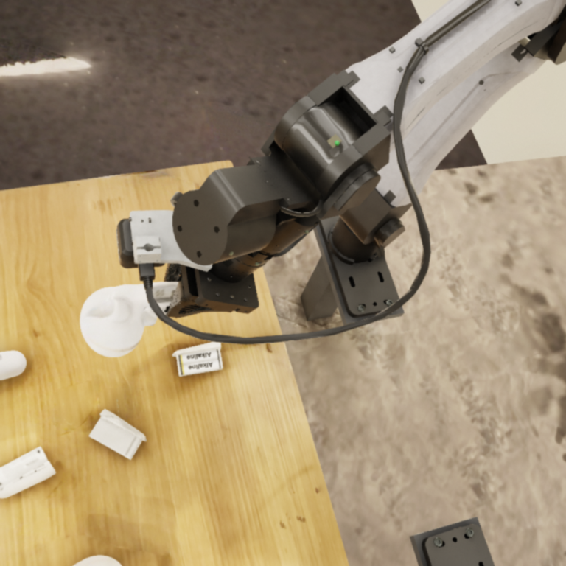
which nearer the white battery pack near 212,361 or the white controller near 115,320 = the white controller
the surface at 500,370 observed depth = 100 cm
camera-nearest of the surface at 485,414 and the surface at 281,247 = the surface at 281,247
depth at the surface at 374,218 = 66 cm
closer: the surface at 539,186 or the surface at 149,214 = the surface at 149,214
